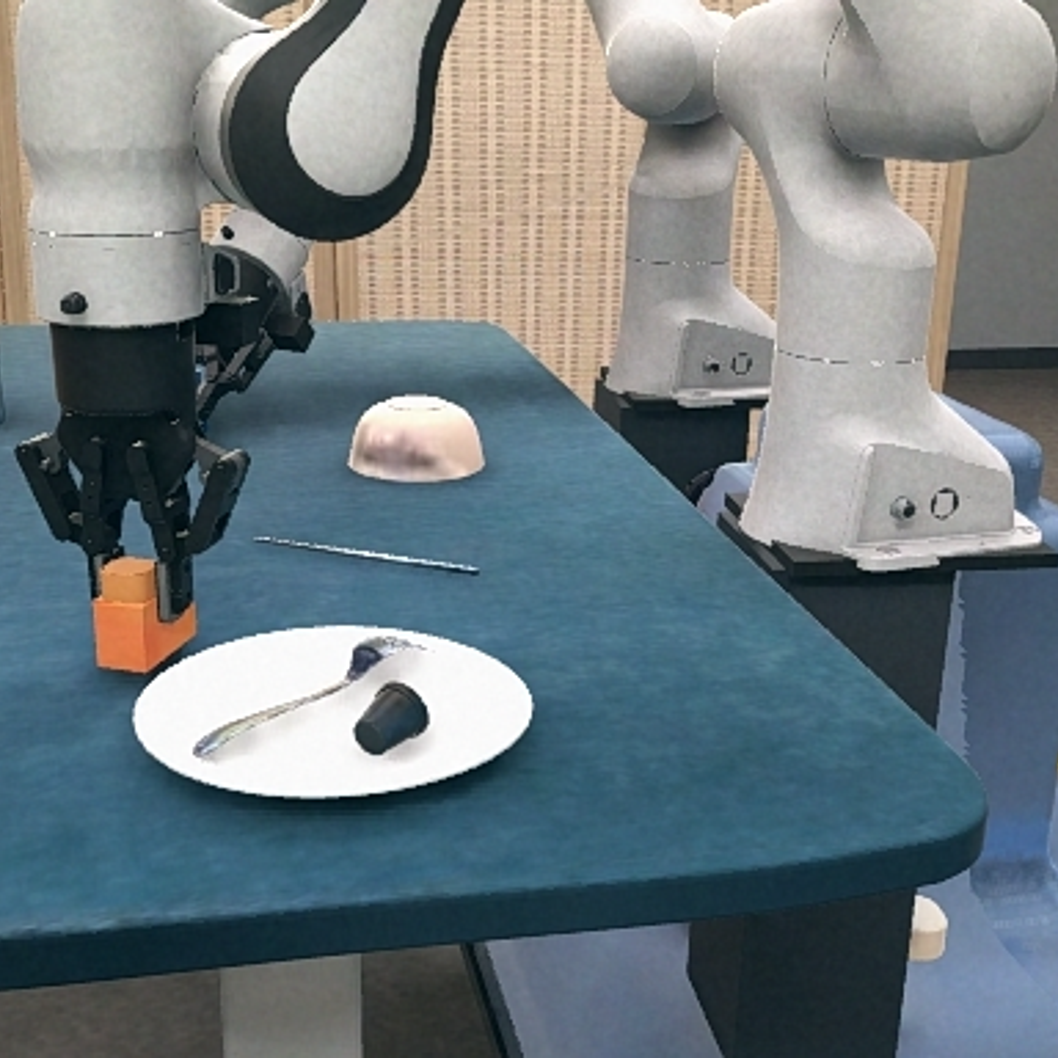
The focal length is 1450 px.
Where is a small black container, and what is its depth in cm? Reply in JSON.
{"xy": [392, 706], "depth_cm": 73.7}
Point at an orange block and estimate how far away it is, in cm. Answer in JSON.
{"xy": [125, 621], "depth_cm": 80.8}
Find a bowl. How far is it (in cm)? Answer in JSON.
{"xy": [420, 425], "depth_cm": 121.9}
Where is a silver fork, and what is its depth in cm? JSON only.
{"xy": [376, 646], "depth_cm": 80.5}
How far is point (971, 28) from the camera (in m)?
0.904
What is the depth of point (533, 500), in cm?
118.2
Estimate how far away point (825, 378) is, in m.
1.028
